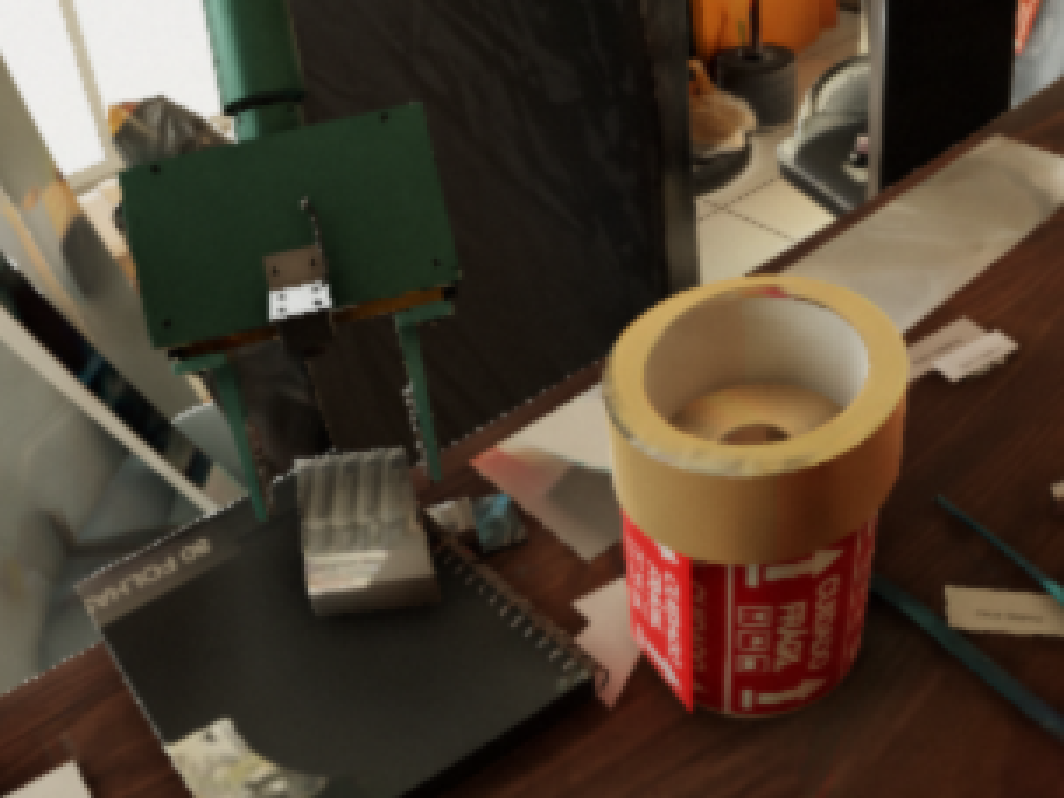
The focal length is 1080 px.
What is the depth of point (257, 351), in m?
0.98
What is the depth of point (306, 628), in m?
0.46
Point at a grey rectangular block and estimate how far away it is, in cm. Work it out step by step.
Position in the image: (365, 544)
Endpoints: (304, 538), (422, 524)
Apparent size = √((422 - 304)² + (538 - 524)²) = 119 px
Real size ≈ 5.7 cm
Distance from the camera = focal length × real size / apparent size = 1080 × 5.7 / 119 = 51.7 cm
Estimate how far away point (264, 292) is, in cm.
49.1
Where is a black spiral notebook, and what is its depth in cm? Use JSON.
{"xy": [229, 652], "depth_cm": 45.4}
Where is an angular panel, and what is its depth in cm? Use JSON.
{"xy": [113, 400], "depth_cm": 50.9}
